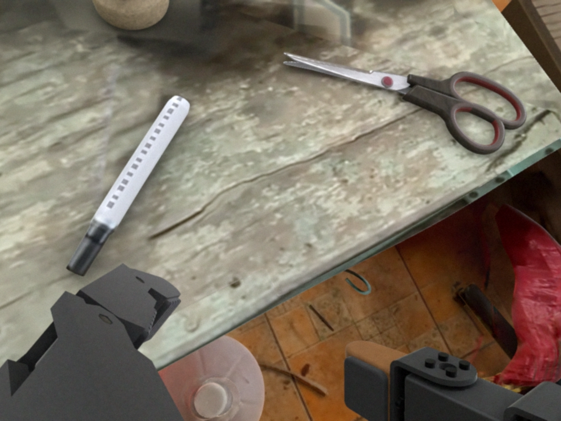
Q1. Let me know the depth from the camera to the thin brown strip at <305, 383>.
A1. About 95.2 cm

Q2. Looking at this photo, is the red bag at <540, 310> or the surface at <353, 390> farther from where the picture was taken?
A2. The red bag at <540, 310>

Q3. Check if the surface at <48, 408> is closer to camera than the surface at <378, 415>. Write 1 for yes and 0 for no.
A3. 1

